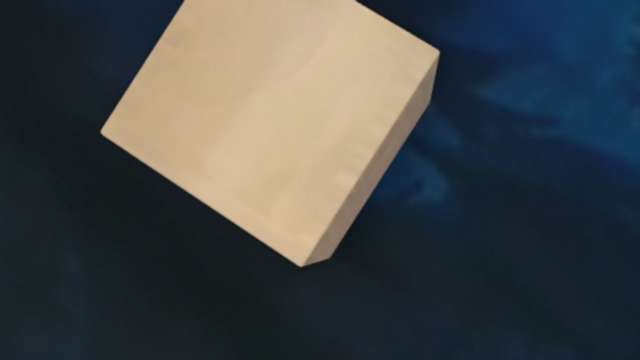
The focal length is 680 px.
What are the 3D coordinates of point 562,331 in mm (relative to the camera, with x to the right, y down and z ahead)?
(72, 45, 202)

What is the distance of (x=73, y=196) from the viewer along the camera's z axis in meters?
0.22

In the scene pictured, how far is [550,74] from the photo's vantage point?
20.9cm

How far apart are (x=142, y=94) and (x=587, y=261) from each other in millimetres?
136

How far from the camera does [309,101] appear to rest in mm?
157

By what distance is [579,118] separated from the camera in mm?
207

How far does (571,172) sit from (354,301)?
0.250ft

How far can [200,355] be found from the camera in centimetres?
21.5

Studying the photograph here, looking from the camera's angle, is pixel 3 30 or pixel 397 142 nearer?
pixel 397 142

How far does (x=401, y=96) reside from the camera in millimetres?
155

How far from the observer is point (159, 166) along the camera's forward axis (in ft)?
0.53

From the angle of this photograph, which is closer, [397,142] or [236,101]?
[236,101]

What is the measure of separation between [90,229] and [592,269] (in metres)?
0.16

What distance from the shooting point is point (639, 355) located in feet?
0.65

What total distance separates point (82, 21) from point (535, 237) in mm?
162

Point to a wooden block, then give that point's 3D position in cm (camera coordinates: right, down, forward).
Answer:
(264,140), at (-1.3, -0.9, 15.8)

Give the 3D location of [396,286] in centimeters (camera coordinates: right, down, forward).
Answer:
(2.3, 3.3, 20.9)

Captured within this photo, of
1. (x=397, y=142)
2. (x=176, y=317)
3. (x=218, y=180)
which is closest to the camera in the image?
(x=218, y=180)
